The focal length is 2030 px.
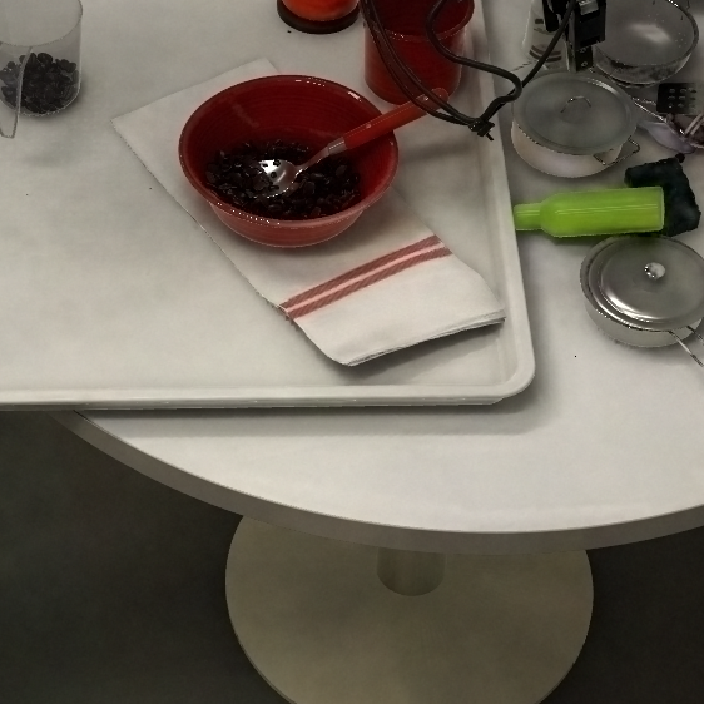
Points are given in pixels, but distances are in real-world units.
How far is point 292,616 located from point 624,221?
2.599 ft

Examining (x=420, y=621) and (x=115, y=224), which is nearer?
(x=115, y=224)

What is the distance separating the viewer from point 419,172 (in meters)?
1.60

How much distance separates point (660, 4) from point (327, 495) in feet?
1.85

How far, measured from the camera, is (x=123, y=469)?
7.601ft

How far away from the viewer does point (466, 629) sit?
7.076 ft

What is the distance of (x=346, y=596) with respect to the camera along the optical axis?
85.68 inches

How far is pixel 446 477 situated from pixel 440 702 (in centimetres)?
75.2

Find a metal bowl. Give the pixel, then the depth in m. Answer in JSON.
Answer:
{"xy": [640, 33], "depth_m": 1.711}

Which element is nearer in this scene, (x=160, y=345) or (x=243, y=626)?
(x=160, y=345)

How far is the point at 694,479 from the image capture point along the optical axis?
1.42m

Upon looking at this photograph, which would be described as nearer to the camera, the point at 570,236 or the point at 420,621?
the point at 570,236

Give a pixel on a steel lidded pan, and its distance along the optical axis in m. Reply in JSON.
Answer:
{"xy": [595, 311], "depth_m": 1.492}

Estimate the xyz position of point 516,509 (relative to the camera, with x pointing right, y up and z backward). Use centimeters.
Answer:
(11.3, -10.8, -139.4)

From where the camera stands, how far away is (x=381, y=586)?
7.156ft

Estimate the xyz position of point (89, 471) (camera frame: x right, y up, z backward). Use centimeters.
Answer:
(-29.8, -13.6, -231.3)

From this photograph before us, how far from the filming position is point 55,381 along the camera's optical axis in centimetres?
144.8

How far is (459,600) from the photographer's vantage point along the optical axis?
2.17 m

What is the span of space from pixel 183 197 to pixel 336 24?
23.7 cm

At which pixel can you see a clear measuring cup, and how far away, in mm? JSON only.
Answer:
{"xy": [39, 84], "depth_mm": 1593}
